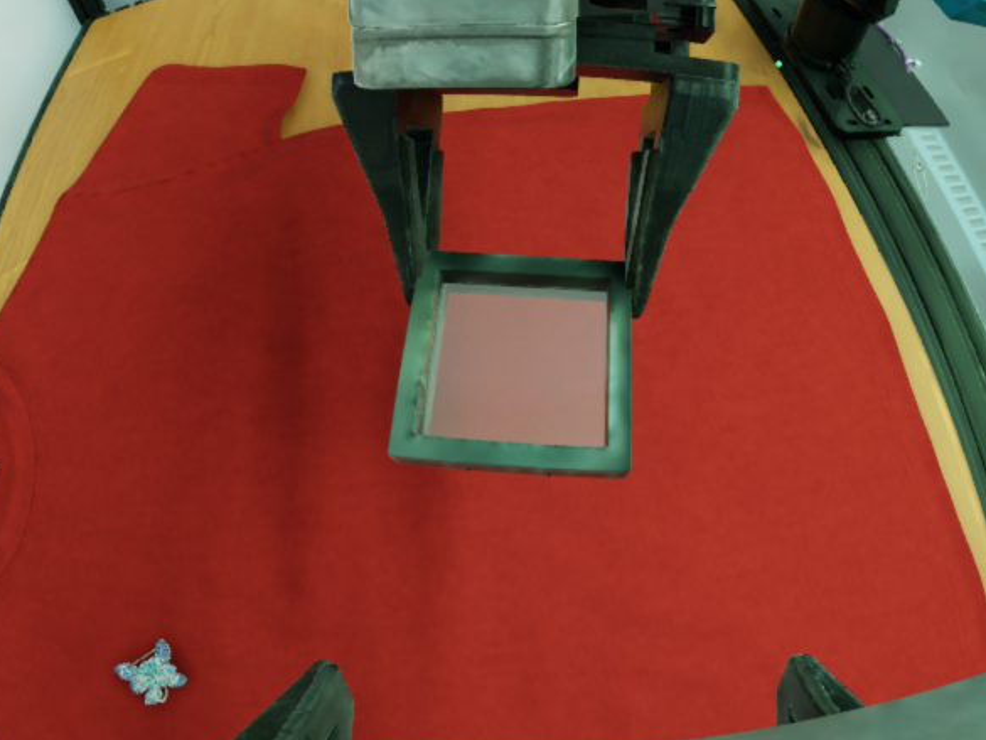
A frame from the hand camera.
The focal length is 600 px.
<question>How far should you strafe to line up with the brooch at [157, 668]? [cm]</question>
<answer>left 20.8 cm</answer>
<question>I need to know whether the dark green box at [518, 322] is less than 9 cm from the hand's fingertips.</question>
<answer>no</answer>
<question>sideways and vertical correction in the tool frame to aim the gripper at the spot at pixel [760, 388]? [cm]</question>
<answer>right 11.4 cm, down 4.6 cm</answer>
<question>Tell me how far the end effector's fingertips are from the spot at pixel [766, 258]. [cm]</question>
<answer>about 31.0 cm</answer>
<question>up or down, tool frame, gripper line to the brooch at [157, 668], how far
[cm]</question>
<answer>down 14.8 cm</answer>
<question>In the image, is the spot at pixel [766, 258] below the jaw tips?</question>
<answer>no</answer>
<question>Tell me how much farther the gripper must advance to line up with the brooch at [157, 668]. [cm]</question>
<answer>about 7.6 cm</answer>
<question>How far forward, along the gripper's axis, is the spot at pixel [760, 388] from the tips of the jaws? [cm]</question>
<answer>about 21.5 cm</answer>
